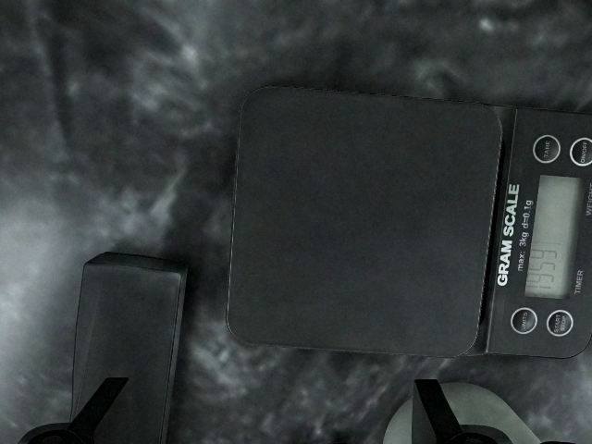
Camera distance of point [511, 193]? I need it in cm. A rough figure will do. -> 32 centimetres
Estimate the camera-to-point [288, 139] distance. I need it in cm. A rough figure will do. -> 30 centimetres
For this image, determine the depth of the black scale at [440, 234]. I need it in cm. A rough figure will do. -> 30 centimetres
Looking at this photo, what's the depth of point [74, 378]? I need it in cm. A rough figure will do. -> 31 centimetres
